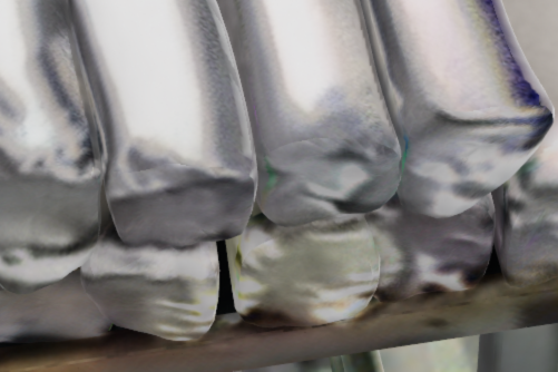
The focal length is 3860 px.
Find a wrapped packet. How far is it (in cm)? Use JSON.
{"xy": [155, 77], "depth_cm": 177.0}
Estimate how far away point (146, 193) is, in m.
1.75
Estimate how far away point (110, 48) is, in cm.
178.5
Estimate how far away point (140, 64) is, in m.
1.78
